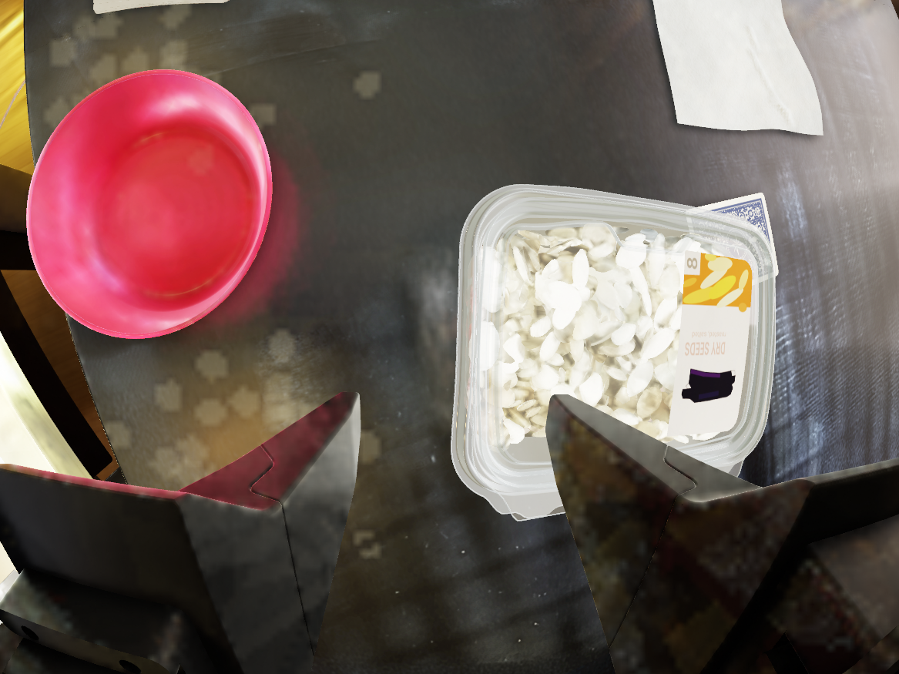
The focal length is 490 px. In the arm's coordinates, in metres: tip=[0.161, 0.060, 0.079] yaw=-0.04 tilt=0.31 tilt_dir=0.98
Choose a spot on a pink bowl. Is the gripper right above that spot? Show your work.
Pink bowl: pixel (118, 212)
Going straight down, the gripper lands at: (384, 343)
Error right in the image ≈ -0.143 m
Error up in the image ≈ 0.069 m
Image right, in the arm's axes = (cos(yaw), sin(yaw)) = (cos(-0.04), sin(-0.04)) = (0.999, -0.040)
Image up, in the arm's axes = (-sin(yaw), cos(yaw)) = (0.040, 0.999)
Move = error right · image right + error up · image up = -0.143 · (0.999, -0.040) + 0.069 · (0.040, 0.999) = (-0.140, 0.075) m
New position = tip + move = (0.161, 0.060) + (-0.140, 0.075) = (0.021, 0.135) m
Length of the move = √((-0.140)² + 0.075²) = 0.159 m
Lined up (within 0.02 m)? 0.159 ≥ 0.02, so no
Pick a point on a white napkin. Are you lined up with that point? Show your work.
White napkin: pixel (733, 74)
Going straight down, the gripper lands at: (384, 343)
Error right in the image ≈ 0.252 m
Error up in the image ≈ 0.201 m
Image right, in the arm's axes = (cos(yaw), sin(yaw)) = (cos(-0.04), sin(-0.04)) = (0.999, -0.040)
Image up, in the arm's axes = (-sin(yaw), cos(yaw)) = (0.040, 0.999)
Move = error right · image right + error up · image up = 0.252 · (0.999, -0.040) + 0.201 · (0.040, 0.999) = (0.260, 0.191) m
New position = tip + move = (0.161, 0.060) + (0.260, 0.191) = (0.421, 0.251) m
Length of the move = √(0.260² + 0.191²) = 0.323 m
Lined up (within 0.02 m)? 0.323 ≥ 0.02, so no
